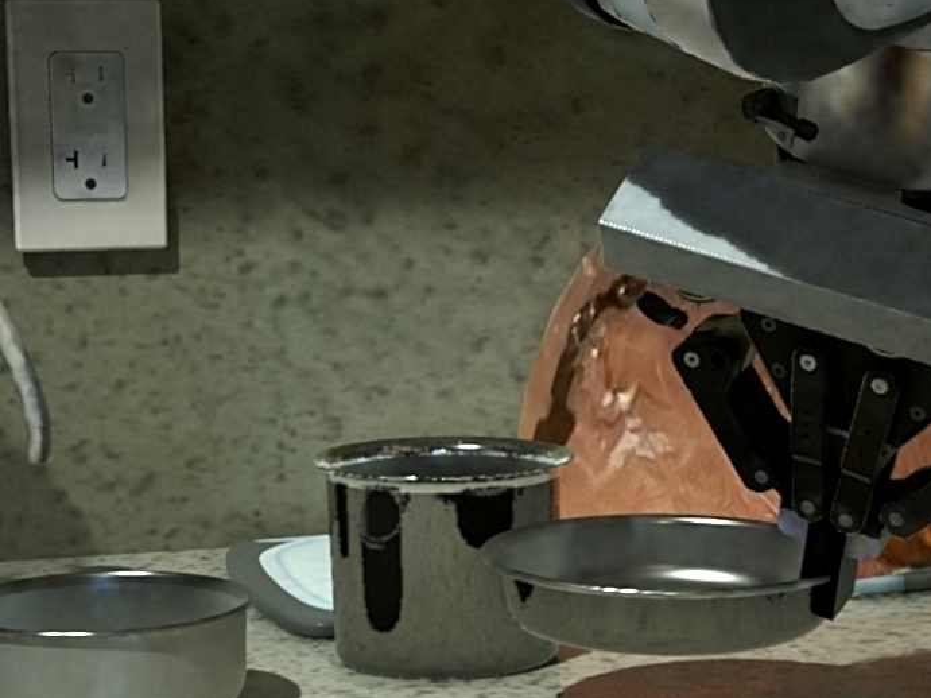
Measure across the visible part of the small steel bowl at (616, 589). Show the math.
True size ≈ 11.3 cm
Edges: (497, 584), (818, 584)
Size in the image = 818 - 497 = 321 px
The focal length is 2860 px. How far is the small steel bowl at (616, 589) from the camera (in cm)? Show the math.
Depth = focal length · true size / size in the image = 2860 · 11.3 / 321 = 100.7 cm
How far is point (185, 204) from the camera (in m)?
1.338
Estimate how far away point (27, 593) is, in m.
1.088
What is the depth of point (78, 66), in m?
1.299
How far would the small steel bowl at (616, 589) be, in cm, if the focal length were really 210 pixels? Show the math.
Depth = focal length · true size / size in the image = 210 · 11.3 / 321 = 7.4 cm
